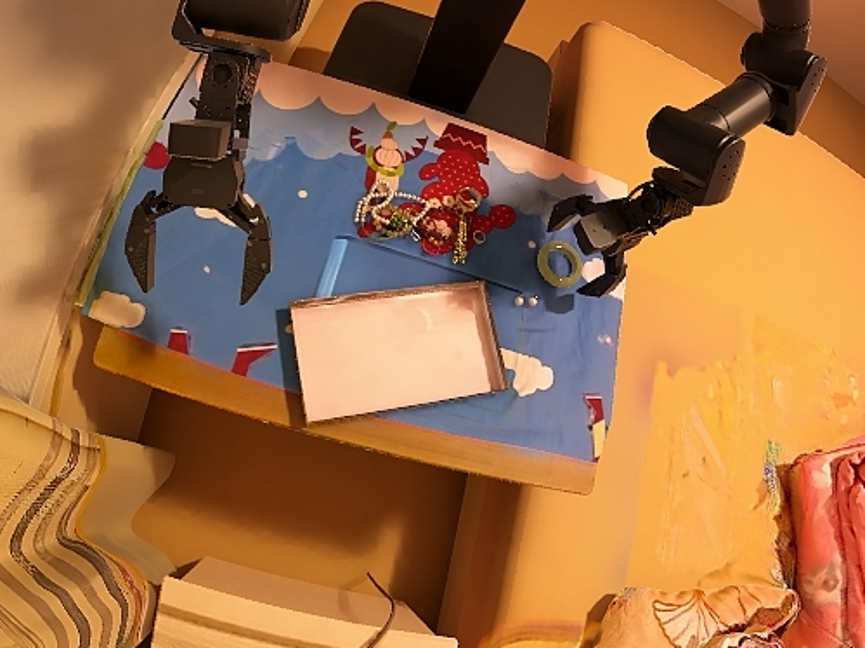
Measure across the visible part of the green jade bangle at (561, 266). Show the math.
Real size ≈ 8.2 cm
Opposite edges: (542, 247), (577, 281)
Apparent size = √((577 - 542)² + (281 - 247)²) = 49 px
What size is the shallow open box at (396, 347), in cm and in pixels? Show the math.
Real size ≈ 30.6 cm
Opposite edges: (296, 363), (497, 332)
Apparent size = √((497 - 296)² + (363 - 332)²) = 203 px
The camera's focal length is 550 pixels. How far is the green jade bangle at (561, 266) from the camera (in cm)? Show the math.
Distance from the camera = focal length · real size / apparent size = 550 · 8.2 / 49 = 92.0 cm
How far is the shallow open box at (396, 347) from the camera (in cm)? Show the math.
Distance from the camera = focal length · real size / apparent size = 550 · 30.6 / 203 = 82.9 cm
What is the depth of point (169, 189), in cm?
49.1
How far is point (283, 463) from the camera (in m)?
1.219
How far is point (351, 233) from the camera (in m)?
0.838
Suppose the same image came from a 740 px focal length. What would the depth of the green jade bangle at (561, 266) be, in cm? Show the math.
Distance from the camera = focal length · real size / apparent size = 740 · 8.2 / 49 = 123.8 cm
